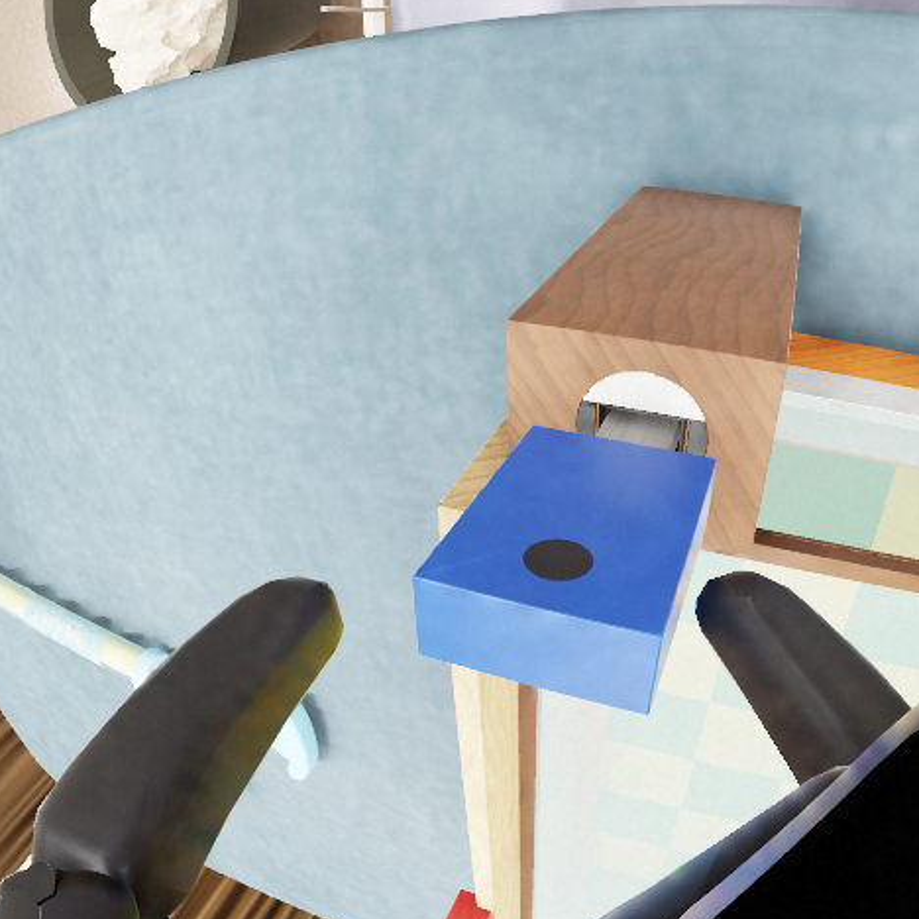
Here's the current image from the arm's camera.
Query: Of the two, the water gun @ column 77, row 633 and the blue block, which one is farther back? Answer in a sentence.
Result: Ranking the water gun @ column 77, row 633 and the blue block by depth, the farther comes out as the water gun.
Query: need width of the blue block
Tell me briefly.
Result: The breadth of the blue block is about 0.028 m.
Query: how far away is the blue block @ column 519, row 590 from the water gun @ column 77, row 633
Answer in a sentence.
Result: Measured in 3D, the distance from the water gun @ column 77, row 633 to the blue block @ column 519, row 590 is 0.490 m.
